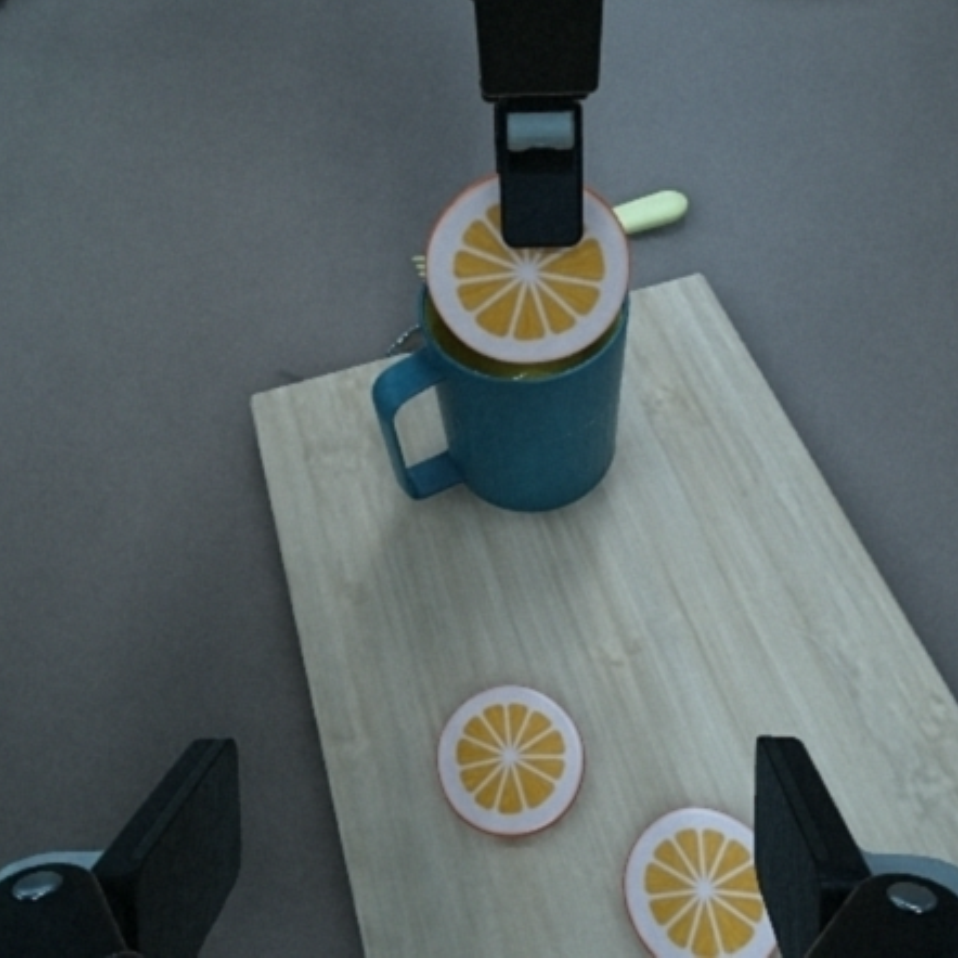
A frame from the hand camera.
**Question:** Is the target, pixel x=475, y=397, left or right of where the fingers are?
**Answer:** left

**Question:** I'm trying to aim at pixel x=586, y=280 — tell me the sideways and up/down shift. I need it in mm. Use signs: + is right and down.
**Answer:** +17, -75

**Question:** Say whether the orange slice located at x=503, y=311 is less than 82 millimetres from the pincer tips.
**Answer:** no

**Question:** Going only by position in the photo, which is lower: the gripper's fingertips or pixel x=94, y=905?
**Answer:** pixel x=94, y=905

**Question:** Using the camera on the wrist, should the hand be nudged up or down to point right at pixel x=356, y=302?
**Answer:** up

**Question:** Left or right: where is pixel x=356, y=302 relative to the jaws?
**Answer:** left

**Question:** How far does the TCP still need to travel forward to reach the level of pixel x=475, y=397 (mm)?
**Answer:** 236

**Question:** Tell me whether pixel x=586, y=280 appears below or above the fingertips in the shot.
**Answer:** above

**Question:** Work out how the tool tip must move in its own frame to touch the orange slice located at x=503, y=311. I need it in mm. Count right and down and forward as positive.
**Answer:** -6, -67, +139

